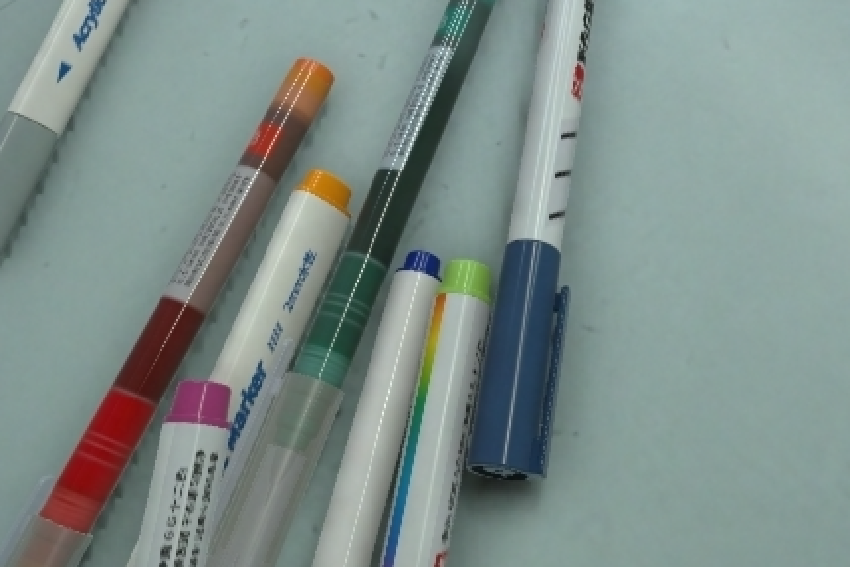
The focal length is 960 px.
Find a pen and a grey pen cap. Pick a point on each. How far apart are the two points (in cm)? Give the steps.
Pen: at (270, 141), depth ≈ 20.0 cm
Grey pen cap: at (2, 165), depth ≈ 20.9 cm
Offset in the image plane ≈ 6.1 cm
Depth offset = 20.9 - 20.0 = 0.9 cm
Total distance = sqrt(offset in the image plane^2 + depth offset^2) = sqrt(6.1^2 + 0.9^2) = 6.2 cm
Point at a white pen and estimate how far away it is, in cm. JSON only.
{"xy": [428, 451], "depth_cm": 16.0}
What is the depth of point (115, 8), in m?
0.23
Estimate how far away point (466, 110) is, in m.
0.21
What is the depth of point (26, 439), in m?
0.19
